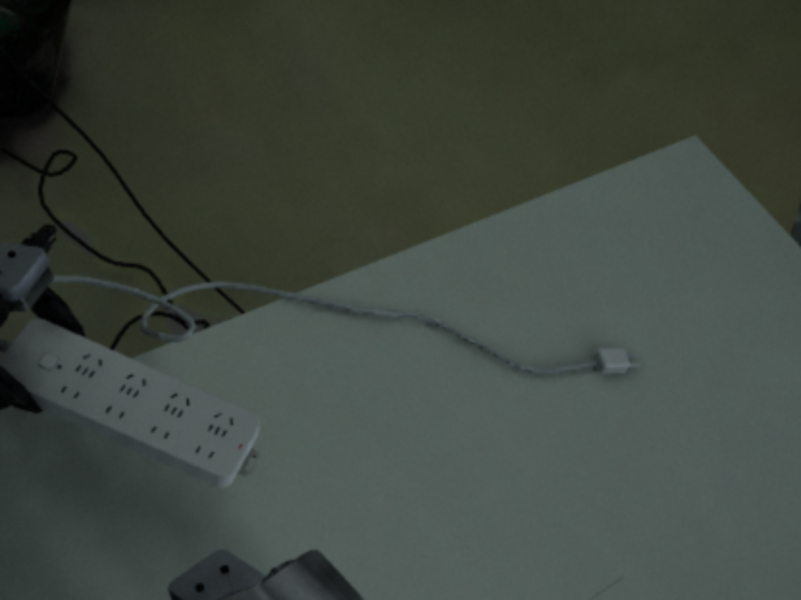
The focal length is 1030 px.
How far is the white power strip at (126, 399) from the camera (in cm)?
87.9
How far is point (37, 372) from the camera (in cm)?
83.9
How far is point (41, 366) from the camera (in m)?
0.842
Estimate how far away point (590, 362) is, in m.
1.120
